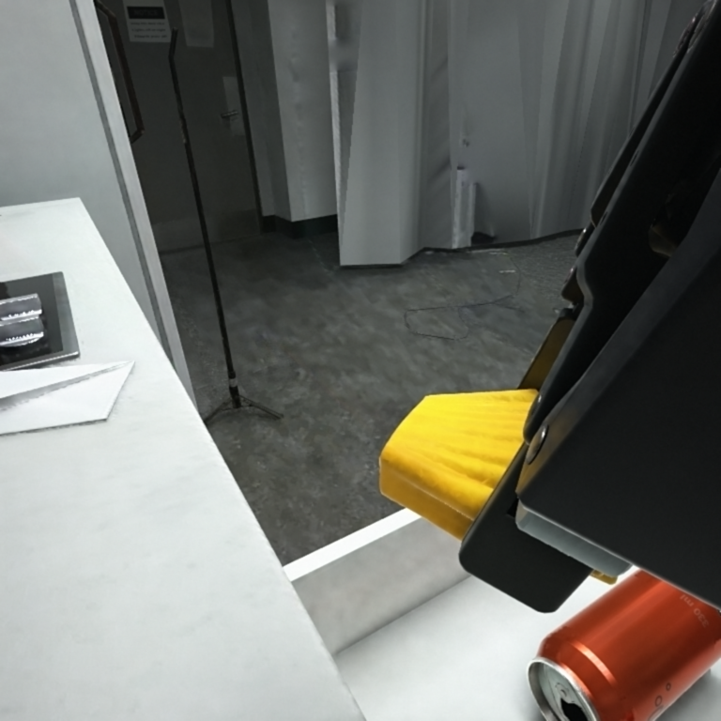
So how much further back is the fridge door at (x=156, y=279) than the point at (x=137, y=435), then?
45.1 inches

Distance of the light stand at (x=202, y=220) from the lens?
63.2 inches

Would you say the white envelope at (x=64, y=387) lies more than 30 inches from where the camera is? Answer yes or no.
No

